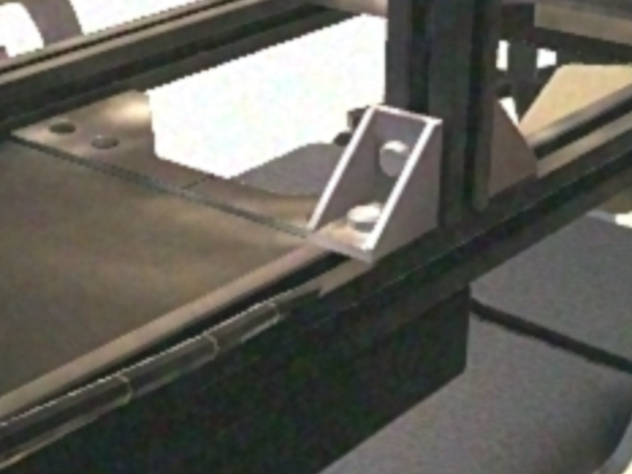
Q: How far into the scene is the spot at pixel (438, 315), counting from the camera? Round it.
A: 0.37 m
Q: How far is the spot at pixel (557, 128) from me, looking through this camera? Round it.
A: 0.42 m
Q: how far away is the spot at pixel (226, 58) from the camera in this shot
Round it.
A: 0.54 m
Q: Tell me how much more distant the spot at pixel (470, 442) is than the spot at pixel (231, 467). Round it.
A: 0.60 m
Q: Relative to the camera, is the spot at pixel (511, 380) farther off than the spot at pixel (587, 258)? True or false?
A: false
